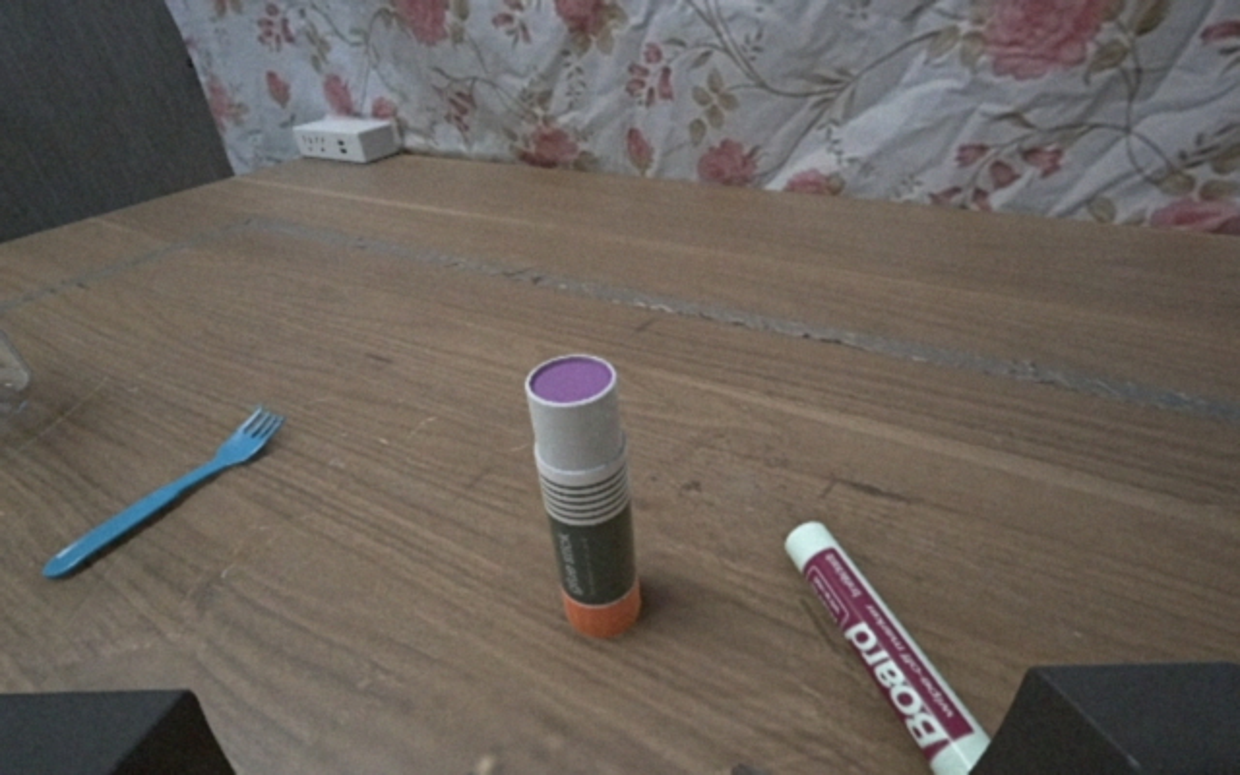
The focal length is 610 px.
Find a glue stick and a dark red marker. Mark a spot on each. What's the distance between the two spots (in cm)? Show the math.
Glue stick: at (564, 388), depth ≈ 16.2 cm
Dark red marker: at (946, 725), depth ≈ 16.0 cm
Gap across the image ≈ 13.5 cm
Depth gap = 16.2 - 16.0 = 0.2 cm
Distance = sqrt(gap across the image^2 + depth gap^2) = sqrt(13.5^2 + 0.2^2) = 13.5 cm
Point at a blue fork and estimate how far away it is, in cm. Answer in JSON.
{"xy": [241, 450], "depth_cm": 30.5}
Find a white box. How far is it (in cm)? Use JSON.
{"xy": [349, 136], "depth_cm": 79.4}
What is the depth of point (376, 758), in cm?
18.1
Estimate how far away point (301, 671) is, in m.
0.21
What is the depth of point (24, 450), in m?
0.32
